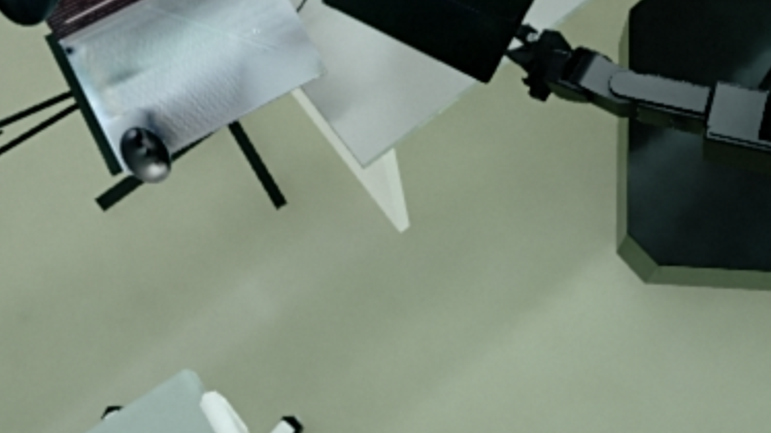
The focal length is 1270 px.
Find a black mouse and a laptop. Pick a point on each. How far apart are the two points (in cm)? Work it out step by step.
Black mouse: at (149, 163), depth ≈ 191.6 cm
Laptop: at (170, 31), depth ≈ 201.8 cm
Difference in the image plane ≈ 20.1 cm
Depth difference = 201.8 − 191.6 = 10.2 cm
Distance = √(difference in the image plane² + depth difference²) = √(20.1² + 10.2²) = 22.5 cm
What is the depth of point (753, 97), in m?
1.861
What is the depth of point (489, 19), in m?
2.162
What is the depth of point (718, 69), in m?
2.643
